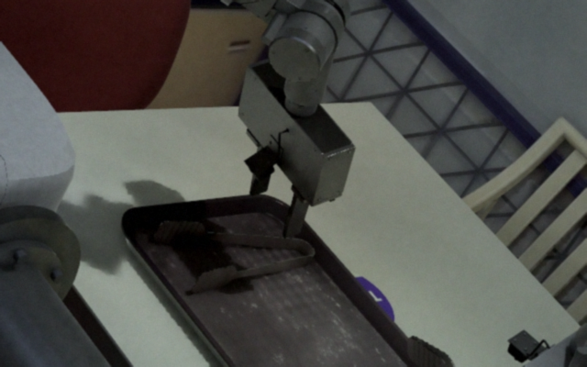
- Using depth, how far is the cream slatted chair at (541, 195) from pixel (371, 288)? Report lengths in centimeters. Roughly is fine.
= 68
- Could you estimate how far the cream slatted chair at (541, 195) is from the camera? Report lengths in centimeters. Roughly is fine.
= 271
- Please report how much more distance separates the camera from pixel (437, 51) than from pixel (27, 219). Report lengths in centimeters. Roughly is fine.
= 165
